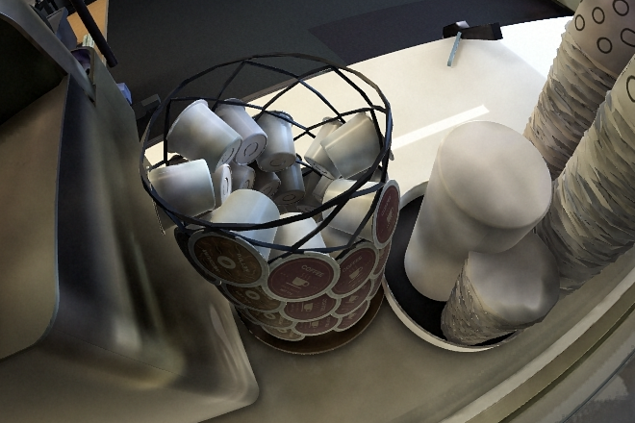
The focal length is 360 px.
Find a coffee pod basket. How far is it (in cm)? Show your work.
Pixel: (275, 296)
Endpoints: (157, 217), (400, 192)
Size in the image = √((400 − 157)² + (217 − 192)²) = 244 px
Actual size ≈ 16.5 cm
Depth = focal length × actual size ÷ size in the image = 360 × 16.5 ÷ 244 = 24.3 cm
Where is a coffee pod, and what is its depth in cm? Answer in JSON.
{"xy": [281, 146], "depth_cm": 31.0}
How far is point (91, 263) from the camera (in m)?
0.148
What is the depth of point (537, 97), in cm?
51.4
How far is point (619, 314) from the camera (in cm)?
24.9
